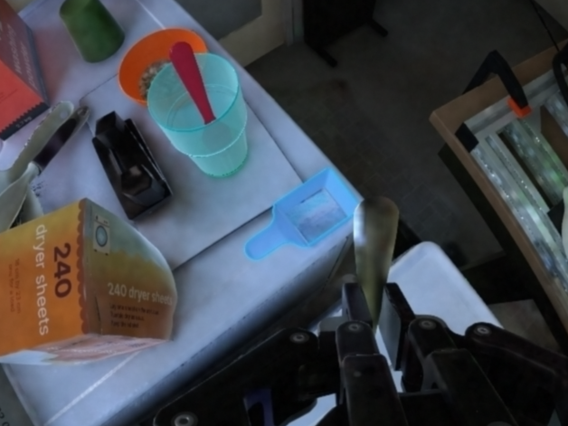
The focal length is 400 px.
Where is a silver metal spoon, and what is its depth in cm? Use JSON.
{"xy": [380, 228], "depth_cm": 15.4}
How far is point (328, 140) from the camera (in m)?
1.454
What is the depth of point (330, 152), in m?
1.444
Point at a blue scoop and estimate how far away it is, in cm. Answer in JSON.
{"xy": [322, 216], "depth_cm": 45.1}
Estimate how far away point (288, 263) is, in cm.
44.3
